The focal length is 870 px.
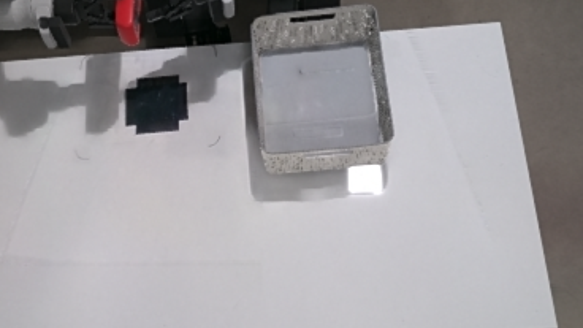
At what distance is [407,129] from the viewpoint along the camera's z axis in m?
2.08

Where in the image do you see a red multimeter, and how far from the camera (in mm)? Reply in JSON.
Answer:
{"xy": [127, 11], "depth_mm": 1866}

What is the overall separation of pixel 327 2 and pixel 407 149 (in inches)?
40.02

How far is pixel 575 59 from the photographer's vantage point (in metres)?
3.02

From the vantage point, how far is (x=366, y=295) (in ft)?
6.28

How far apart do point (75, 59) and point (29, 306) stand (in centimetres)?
64.4

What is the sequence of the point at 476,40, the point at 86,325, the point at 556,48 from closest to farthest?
the point at 86,325, the point at 476,40, the point at 556,48

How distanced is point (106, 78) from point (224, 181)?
16.27 inches

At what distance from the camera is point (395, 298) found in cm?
191.1

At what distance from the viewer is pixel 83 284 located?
1.93 metres

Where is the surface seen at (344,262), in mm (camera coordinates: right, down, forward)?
(117, 218, 1946)

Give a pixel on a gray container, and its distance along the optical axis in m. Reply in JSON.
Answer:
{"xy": [342, 87], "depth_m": 2.122}

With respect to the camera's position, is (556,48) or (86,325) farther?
(556,48)

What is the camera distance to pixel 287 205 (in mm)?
2004

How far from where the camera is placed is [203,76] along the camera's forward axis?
2.15m

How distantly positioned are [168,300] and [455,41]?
934 mm

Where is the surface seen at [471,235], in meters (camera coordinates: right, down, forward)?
(0.396, 0.159, 1.969)

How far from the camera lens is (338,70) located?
2.14 m

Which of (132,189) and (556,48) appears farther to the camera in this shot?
(556,48)
